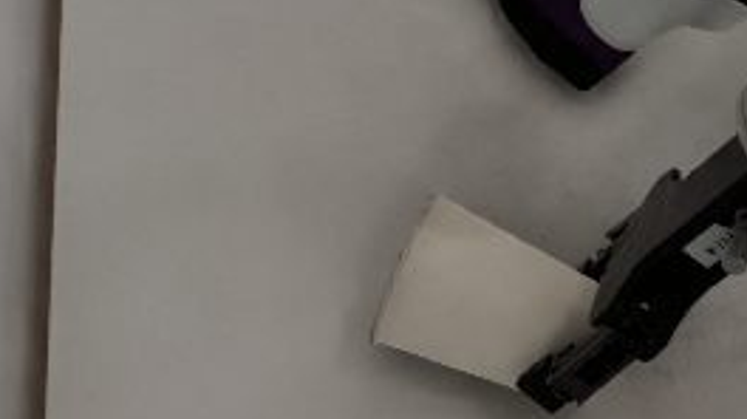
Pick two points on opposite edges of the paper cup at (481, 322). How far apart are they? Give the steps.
Real size ≈ 5.8 cm
Endpoints: (458, 369), (522, 241)
Size in the image = √((522 − 458)² + (369 − 241)²) = 143 px
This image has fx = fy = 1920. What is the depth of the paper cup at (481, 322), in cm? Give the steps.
Distance = focal length × real size / size in the image = 1920 × 5.8 / 143 = 77.9 cm
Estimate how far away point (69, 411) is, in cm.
82.6
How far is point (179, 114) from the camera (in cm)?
88.9
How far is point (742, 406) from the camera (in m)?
0.786
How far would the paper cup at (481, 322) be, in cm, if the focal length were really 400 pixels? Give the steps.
Distance = focal length × real size / size in the image = 400 × 5.8 / 143 = 16.2 cm
